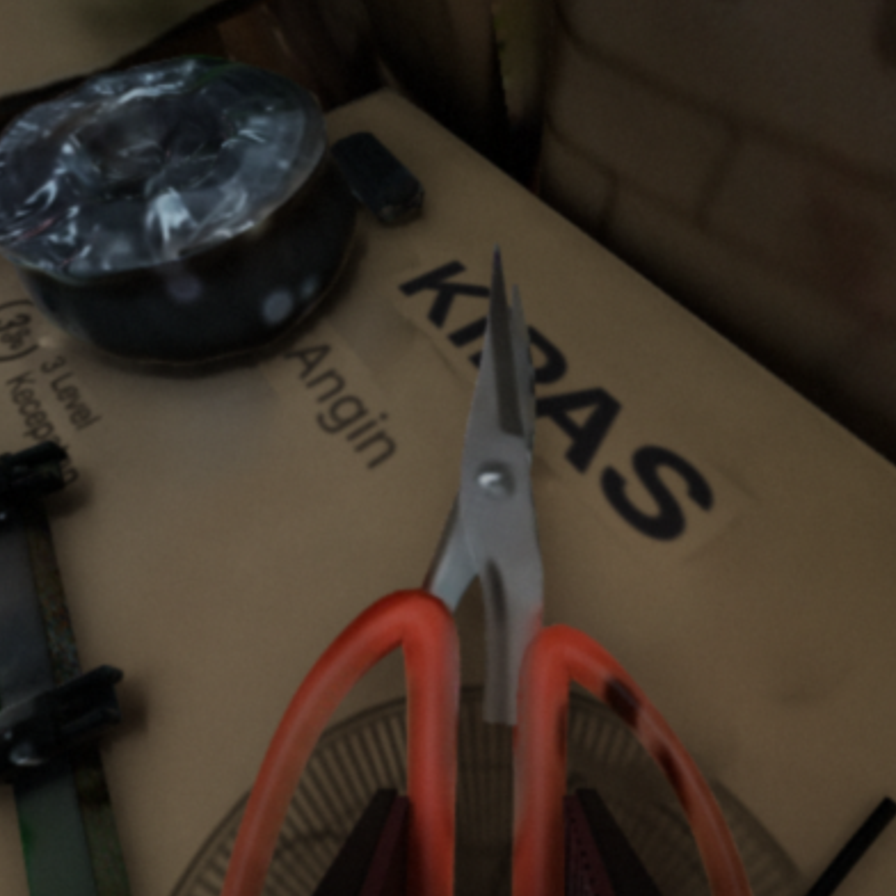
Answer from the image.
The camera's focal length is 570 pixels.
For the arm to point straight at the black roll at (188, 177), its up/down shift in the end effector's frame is 213 millimetres up.
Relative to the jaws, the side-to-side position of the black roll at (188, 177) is 120 millimetres to the left.
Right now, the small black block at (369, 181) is 280 millimetres from the gripper tips.
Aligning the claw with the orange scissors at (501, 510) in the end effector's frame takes 4 millimetres to the right and 73 millimetres up.
